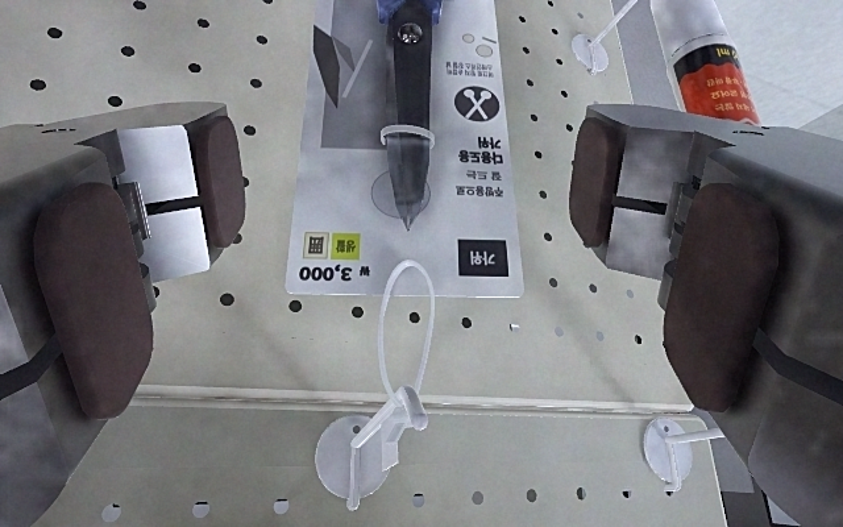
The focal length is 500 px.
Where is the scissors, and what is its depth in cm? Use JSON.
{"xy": [397, 203], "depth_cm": 16.3}
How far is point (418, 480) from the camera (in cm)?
22.0
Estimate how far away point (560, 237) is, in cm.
30.4
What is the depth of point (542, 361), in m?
0.268
